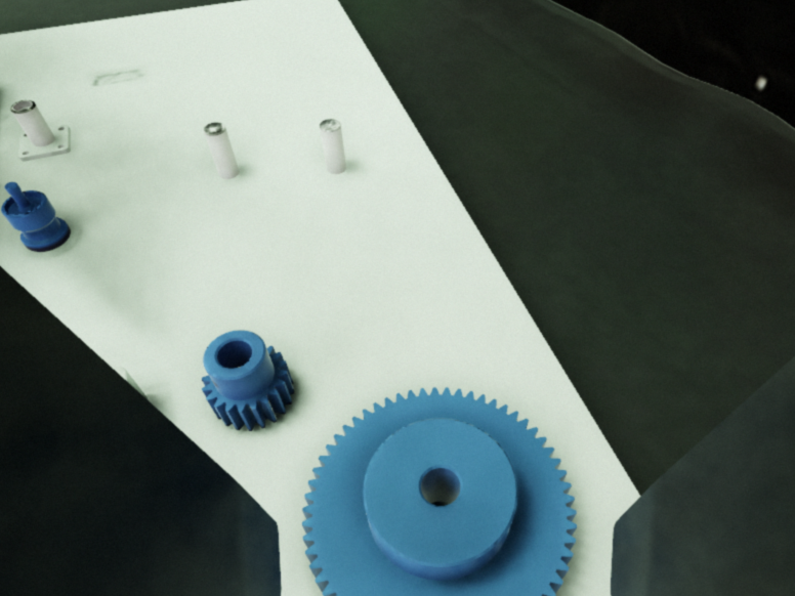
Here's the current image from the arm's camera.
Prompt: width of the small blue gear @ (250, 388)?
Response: 2.1 centimetres

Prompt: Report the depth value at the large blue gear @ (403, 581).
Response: 12.1 centimetres

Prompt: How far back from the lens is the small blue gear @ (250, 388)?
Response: 14.3 centimetres

